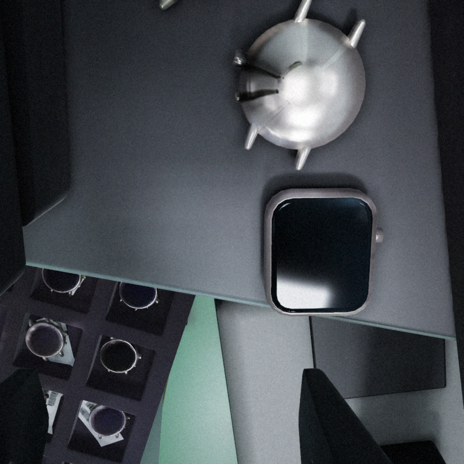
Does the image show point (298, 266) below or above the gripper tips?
above
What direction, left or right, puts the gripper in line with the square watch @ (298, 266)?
right
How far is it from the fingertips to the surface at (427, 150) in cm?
13.0
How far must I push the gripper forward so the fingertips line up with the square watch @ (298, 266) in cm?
8.2
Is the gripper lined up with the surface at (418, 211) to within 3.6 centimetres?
no
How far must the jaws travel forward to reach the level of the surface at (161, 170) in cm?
10.2
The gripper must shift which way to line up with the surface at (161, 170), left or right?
left
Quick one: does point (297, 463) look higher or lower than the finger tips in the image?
lower
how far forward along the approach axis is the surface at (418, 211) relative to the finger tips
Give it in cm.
9.9
